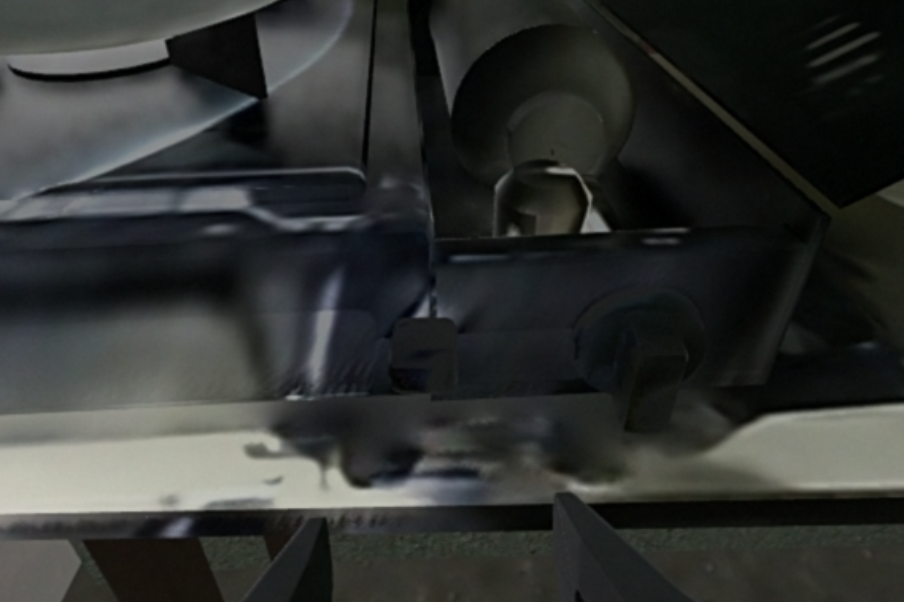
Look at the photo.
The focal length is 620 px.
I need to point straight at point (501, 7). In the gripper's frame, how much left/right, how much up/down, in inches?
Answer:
You'd move 1.2 inches to the right and 3.5 inches up.
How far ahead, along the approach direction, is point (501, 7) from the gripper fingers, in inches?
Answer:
6.7 inches ahead.
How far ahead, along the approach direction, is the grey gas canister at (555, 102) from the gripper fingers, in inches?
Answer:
4.6 inches ahead.
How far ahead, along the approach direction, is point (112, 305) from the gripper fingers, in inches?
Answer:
2.0 inches ahead.
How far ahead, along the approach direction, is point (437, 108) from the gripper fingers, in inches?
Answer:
9.6 inches ahead.
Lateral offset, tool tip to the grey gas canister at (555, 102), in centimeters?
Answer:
Maybe 4.2 centimeters to the right.
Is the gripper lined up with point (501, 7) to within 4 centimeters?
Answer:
Nope
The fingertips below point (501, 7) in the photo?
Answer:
Yep.
